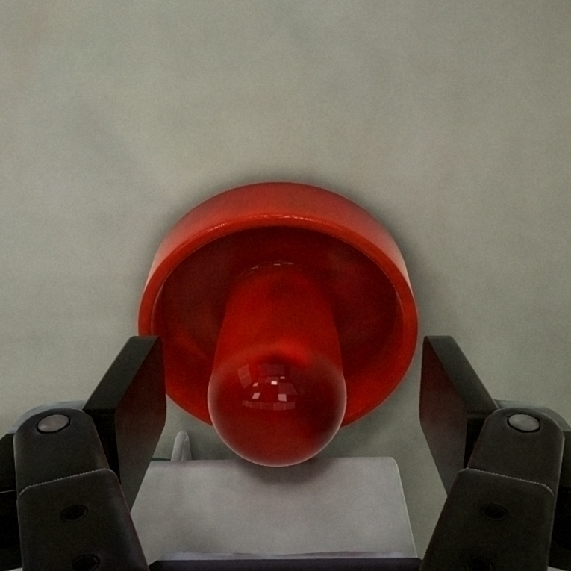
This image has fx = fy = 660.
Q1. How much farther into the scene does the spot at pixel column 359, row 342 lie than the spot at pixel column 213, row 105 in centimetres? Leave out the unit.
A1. 3.1

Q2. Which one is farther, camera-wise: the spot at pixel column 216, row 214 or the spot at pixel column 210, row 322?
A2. spot at pixel column 210, row 322

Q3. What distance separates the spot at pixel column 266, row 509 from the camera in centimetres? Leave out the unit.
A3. 16.5

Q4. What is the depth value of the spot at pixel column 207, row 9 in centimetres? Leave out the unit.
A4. 14.9

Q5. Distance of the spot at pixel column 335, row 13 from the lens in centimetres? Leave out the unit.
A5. 15.0

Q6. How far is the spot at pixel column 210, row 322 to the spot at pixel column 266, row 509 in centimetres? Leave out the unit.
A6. 5.3

